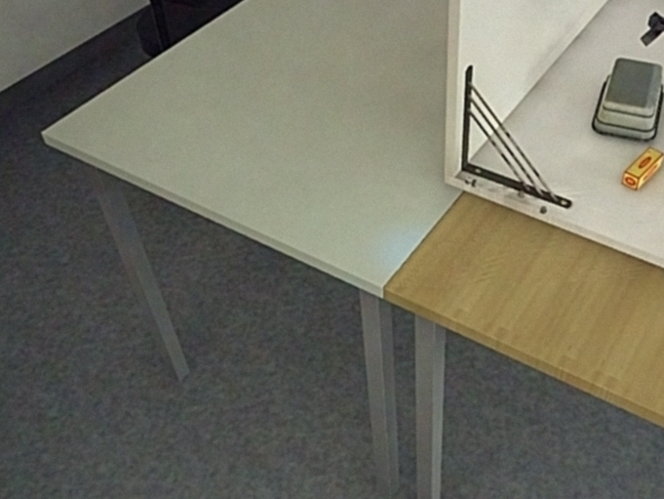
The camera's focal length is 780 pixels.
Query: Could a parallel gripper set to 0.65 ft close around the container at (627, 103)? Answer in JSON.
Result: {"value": true}
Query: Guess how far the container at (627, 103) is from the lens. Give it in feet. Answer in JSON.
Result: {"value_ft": 4.3}
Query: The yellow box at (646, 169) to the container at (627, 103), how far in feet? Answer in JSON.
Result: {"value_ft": 0.4}
